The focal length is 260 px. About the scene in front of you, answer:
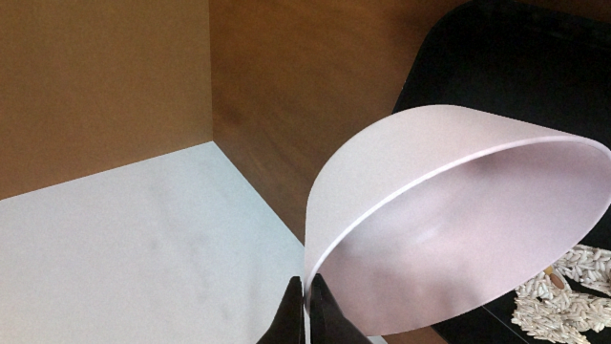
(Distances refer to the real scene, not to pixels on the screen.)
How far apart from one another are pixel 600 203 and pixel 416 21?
0.136m

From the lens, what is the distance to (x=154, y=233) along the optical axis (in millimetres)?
332

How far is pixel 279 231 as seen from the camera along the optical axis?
37.7 centimetres

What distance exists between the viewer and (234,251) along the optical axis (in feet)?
1.114

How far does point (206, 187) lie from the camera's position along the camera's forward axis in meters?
0.405

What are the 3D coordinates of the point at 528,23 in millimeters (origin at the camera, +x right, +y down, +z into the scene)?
(100, -67, 116)

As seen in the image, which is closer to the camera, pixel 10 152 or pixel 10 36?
pixel 10 36

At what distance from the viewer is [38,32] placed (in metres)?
0.255

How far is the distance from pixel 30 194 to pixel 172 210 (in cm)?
17.2

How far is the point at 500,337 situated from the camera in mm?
181

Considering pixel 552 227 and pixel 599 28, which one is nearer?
pixel 599 28

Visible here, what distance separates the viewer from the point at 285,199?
362 mm

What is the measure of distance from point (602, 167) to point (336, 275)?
0.366 ft

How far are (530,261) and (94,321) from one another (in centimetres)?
35.7

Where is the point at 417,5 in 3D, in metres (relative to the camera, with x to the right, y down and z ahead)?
(0.071, -0.106, 0.164)

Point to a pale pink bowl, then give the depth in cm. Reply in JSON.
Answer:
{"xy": [520, 197], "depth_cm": 12.4}

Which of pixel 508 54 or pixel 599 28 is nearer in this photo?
pixel 599 28

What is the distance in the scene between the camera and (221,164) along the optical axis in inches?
17.62
